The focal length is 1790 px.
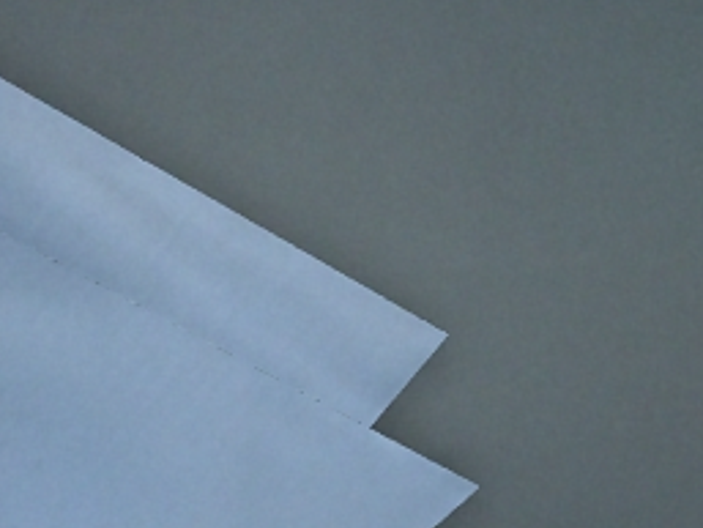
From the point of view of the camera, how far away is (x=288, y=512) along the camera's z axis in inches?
13.10

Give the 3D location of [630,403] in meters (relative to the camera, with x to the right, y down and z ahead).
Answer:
(0.051, 0.025, 0.328)

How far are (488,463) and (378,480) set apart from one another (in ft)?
0.07

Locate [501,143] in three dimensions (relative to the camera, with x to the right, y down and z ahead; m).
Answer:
(0.025, -0.020, 0.304)

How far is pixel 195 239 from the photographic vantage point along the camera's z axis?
0.31 m

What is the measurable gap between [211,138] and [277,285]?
0.03 meters

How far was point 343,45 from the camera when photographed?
0.968ft

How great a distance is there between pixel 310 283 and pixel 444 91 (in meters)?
0.04

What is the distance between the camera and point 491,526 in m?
0.34

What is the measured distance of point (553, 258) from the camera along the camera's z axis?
314 millimetres

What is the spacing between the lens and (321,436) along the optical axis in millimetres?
326

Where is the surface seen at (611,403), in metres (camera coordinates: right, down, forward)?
(0.047, 0.025, 0.328)

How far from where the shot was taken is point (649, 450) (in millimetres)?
333

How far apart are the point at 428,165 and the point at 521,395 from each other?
0.161ft

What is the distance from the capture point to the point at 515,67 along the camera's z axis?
29.8cm

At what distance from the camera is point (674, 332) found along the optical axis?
1.056 feet
